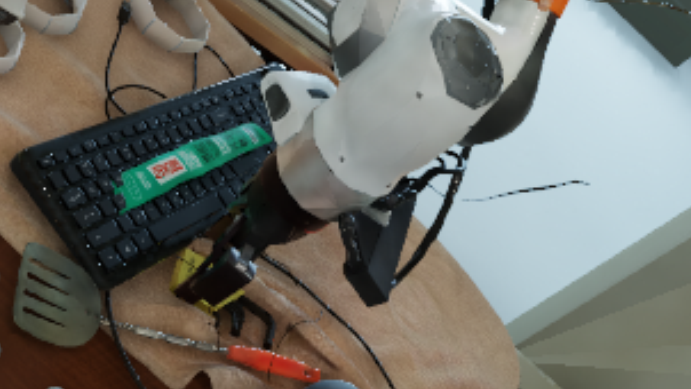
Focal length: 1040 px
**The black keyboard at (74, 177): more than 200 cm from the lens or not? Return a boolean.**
False

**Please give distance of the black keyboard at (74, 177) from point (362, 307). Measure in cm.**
36.7 cm.

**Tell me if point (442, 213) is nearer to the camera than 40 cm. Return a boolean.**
False

